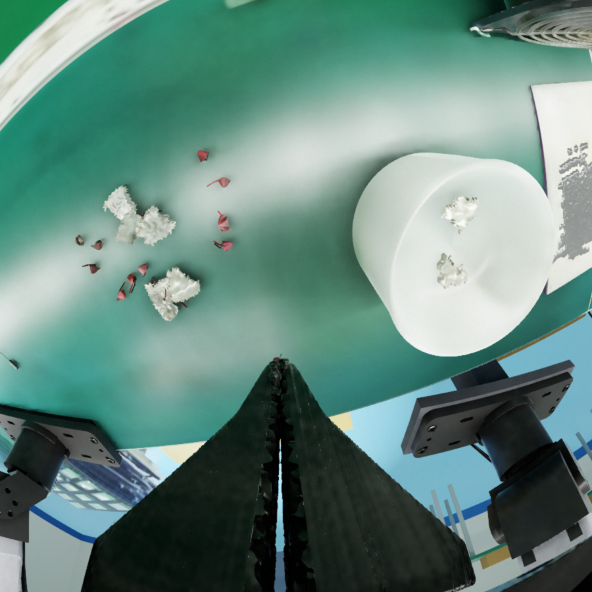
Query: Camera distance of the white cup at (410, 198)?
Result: 0.10 m
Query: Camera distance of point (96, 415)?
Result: 0.24 m
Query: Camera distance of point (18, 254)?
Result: 0.15 m
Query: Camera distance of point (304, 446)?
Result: 0.05 m
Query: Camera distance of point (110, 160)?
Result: 0.13 m
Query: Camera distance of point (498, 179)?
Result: 0.10 m
